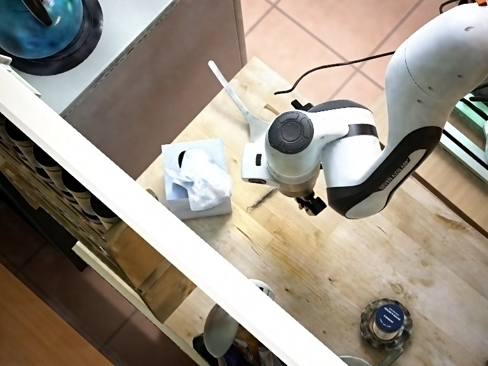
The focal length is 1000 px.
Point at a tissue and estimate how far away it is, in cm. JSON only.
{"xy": [216, 181], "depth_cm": 181.5}
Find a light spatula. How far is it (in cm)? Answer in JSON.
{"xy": [260, 133], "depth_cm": 199.1}
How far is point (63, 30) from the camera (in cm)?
200.4
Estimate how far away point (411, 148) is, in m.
1.40
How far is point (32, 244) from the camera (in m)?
2.90
